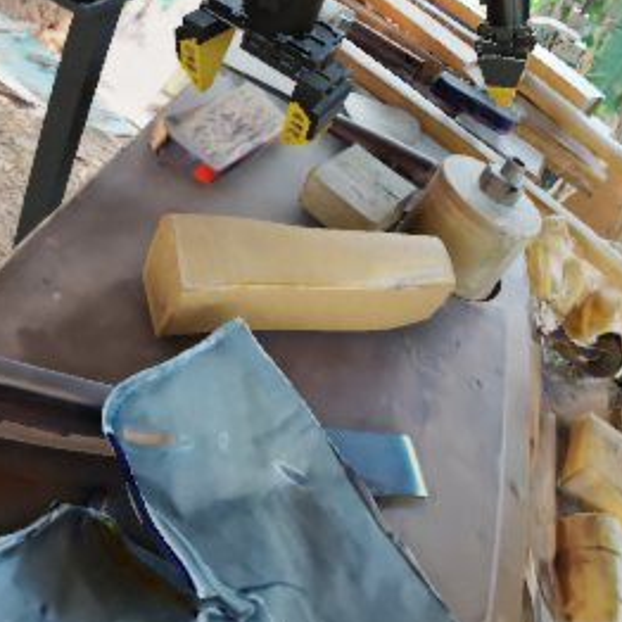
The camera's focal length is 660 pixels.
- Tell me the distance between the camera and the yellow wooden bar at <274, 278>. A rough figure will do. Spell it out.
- fifteen inches
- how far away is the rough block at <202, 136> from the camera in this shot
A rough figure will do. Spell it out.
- twenty inches
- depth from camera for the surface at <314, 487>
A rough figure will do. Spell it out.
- thirteen inches
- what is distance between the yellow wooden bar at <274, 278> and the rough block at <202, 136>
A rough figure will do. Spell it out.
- seven inches
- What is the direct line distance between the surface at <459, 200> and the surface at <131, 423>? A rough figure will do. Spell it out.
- twelve inches
